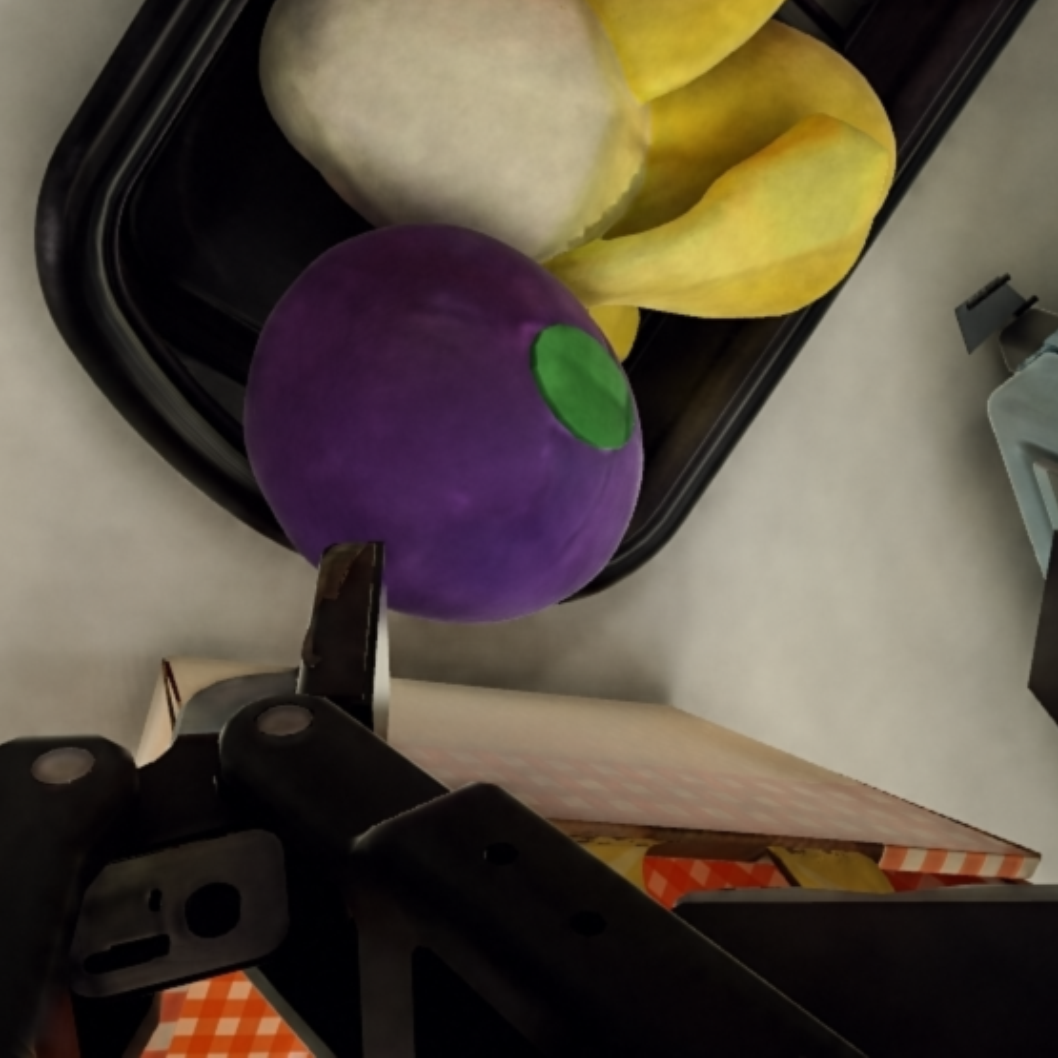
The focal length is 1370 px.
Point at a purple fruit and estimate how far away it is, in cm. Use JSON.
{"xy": [456, 433], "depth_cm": 20.7}
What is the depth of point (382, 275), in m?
0.210
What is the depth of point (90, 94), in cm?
22.0
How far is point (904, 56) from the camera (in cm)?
28.9
